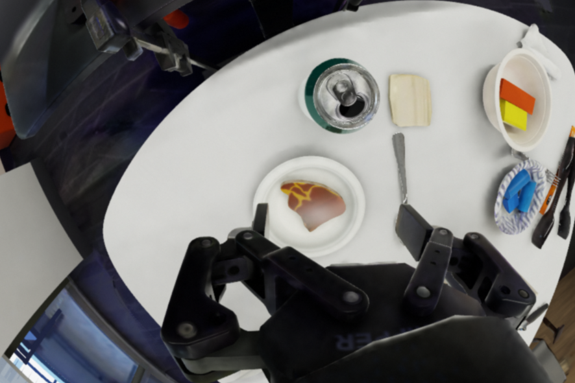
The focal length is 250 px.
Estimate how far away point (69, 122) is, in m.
0.935
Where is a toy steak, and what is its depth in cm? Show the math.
Pixel: (324, 199)
Edge pixels: (291, 209), (330, 187)
Size in the image = sqrt((330 - 291)^2 + (209 - 187)^2) = 45 px
True size: about 5.9 cm
Depth = focal length * true size / size in the image = 250 * 5.9 / 45 = 32.8 cm
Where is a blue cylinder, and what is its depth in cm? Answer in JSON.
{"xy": [524, 196], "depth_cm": 33.3}
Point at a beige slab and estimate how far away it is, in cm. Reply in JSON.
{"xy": [409, 91], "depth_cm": 28.5}
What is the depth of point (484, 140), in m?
0.319
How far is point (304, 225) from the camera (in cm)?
36.1
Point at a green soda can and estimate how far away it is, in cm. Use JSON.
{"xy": [333, 100], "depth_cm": 18.7}
